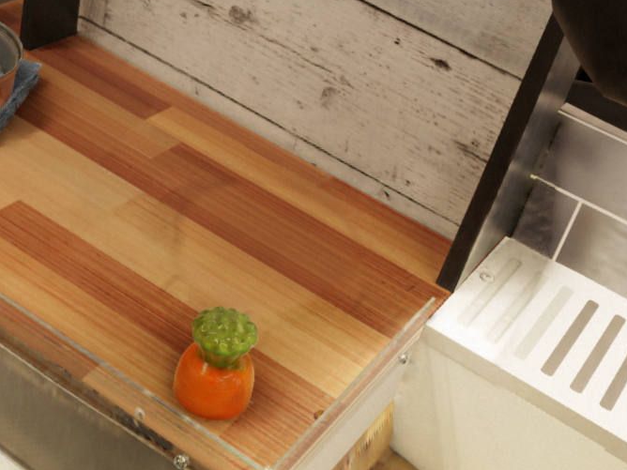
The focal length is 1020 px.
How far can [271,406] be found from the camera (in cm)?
49.5

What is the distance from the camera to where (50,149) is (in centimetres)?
61.9

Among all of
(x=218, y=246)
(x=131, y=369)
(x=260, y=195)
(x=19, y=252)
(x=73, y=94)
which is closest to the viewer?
(x=131, y=369)

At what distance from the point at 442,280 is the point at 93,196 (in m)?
0.21

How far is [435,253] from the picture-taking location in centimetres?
62.3

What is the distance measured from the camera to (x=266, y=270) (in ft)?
1.89

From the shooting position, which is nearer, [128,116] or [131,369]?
[131,369]

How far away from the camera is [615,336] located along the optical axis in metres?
0.60

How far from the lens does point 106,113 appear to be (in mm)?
664

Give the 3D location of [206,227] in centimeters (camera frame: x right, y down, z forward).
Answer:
(-6.1, -0.4, 59.4)

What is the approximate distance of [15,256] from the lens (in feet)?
1.77

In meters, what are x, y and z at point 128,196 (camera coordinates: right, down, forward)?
(-0.108, -0.022, 0.600)

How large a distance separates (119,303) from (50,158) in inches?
5.10

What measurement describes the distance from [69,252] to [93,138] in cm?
11.2

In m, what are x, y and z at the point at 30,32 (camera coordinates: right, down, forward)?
(-0.190, -0.136, 0.695)

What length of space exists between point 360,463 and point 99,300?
17.8 centimetres

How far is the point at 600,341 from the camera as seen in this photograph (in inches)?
23.24

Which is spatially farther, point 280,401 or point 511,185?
point 511,185

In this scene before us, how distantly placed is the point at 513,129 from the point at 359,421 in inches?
6.98

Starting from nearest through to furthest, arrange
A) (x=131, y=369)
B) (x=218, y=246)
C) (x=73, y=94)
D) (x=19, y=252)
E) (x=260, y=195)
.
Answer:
(x=131, y=369)
(x=19, y=252)
(x=218, y=246)
(x=260, y=195)
(x=73, y=94)

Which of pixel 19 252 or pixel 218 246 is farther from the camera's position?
pixel 218 246

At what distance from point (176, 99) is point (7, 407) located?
0.25 metres

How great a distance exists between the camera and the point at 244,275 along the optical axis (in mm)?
568
